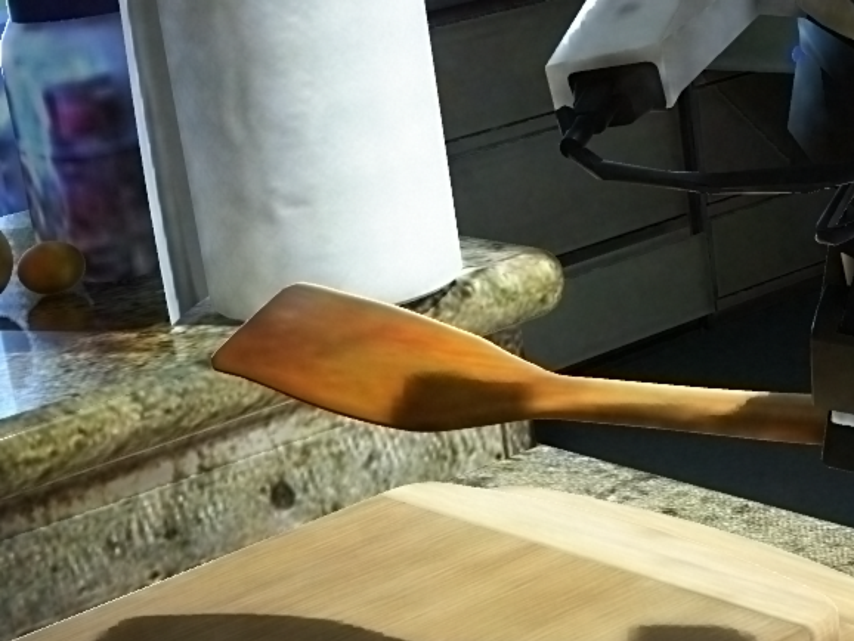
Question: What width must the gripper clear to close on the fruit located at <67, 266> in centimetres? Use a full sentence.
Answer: Side to side, the width of the fruit located at <67, 266> is about 3.8 cm.

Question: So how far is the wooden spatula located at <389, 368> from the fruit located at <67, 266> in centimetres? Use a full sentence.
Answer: The segment joining the wooden spatula located at <389, 368> and the fruit located at <67, 266> has a length of 42.6 cm.

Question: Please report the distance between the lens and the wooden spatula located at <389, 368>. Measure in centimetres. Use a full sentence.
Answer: Looking through the camera, the wooden spatula located at <389, 368> is about 80.0 cm away.

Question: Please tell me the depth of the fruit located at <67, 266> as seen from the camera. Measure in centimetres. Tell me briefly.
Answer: The fruit located at <67, 266> sits 117.3 cm from the camera.

